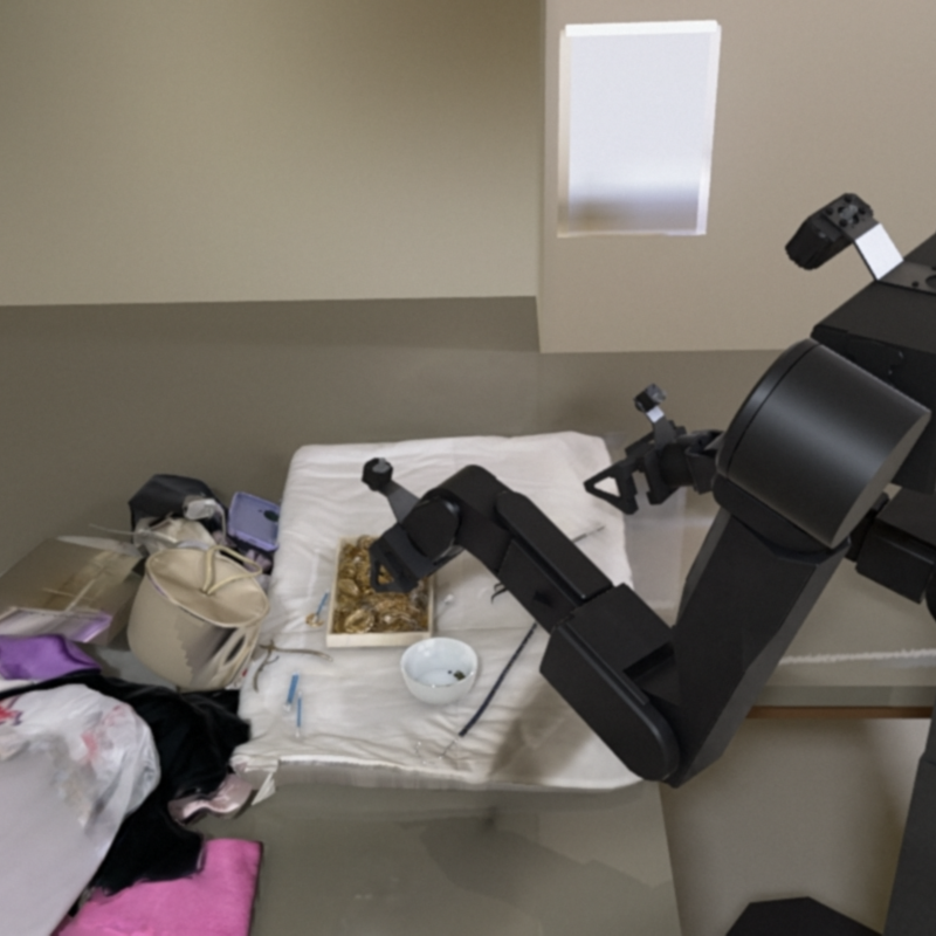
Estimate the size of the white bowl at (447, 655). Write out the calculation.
Real size ≈ 8.5 cm
Opposite edges: (402, 670), (475, 670)
Apparent size = 475 - 402 = 73 px
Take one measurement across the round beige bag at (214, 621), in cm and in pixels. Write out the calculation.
Real size ≈ 14.4 cm
Opposite edges: (138, 589), (257, 639)
Apparent size = √((257 - 138)² + (639 - 589)²) = 129 px
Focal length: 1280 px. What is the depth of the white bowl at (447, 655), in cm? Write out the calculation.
Distance = focal length · real size / apparent size = 1280 · 8.5 / 73 = 149.0 cm
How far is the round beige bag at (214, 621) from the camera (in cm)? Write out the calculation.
Distance = focal length · real size / apparent size = 1280 · 14.4 / 129 = 142.9 cm
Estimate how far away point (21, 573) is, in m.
1.48
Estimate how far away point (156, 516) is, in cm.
171.4
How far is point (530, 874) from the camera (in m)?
1.25
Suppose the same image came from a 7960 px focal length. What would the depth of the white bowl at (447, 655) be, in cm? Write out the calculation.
Distance = focal length · real size / apparent size = 7960 · 8.5 / 73 = 926.8 cm
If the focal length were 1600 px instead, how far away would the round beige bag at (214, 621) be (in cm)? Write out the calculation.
Distance = focal length · real size / apparent size = 1600 · 14.4 / 129 = 178.6 cm
